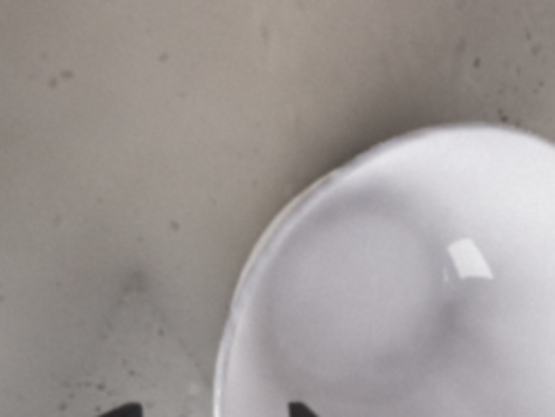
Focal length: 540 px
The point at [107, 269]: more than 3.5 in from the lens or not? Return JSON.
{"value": true}
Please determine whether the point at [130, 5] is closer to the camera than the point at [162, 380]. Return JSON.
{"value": true}
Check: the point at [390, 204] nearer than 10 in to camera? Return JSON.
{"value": true}
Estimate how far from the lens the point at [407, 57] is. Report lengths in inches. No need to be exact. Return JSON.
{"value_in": 7}
